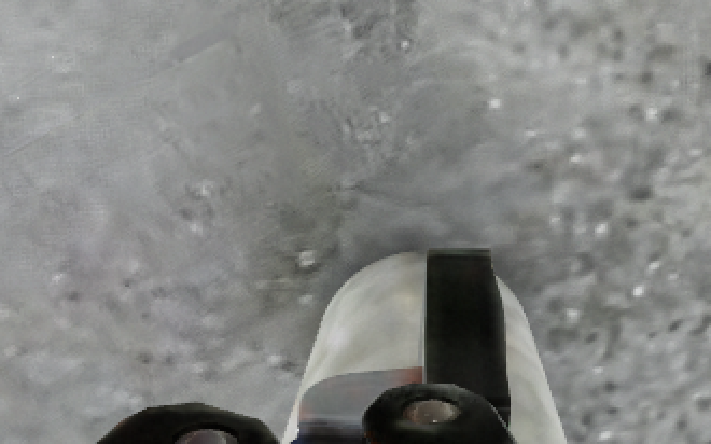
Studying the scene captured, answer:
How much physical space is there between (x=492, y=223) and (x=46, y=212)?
0.438ft

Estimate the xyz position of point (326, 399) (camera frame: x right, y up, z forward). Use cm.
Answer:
(-0.3, -1.6, 13.8)

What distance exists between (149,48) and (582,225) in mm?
136

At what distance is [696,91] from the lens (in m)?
0.430

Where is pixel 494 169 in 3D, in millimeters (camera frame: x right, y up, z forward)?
(41, 15, 441)

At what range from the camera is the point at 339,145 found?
44.1 cm

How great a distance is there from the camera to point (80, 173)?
448 millimetres

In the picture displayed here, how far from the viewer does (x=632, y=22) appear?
0.424 metres

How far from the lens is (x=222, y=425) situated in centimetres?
12.2

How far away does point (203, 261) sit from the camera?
0.457 m

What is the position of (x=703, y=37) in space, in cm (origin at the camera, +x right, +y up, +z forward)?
(9.7, 5.1, 42.4)

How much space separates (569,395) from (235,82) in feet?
0.466

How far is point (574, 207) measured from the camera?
44.5 centimetres

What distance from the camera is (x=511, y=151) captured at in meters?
0.439

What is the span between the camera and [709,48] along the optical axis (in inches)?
16.75
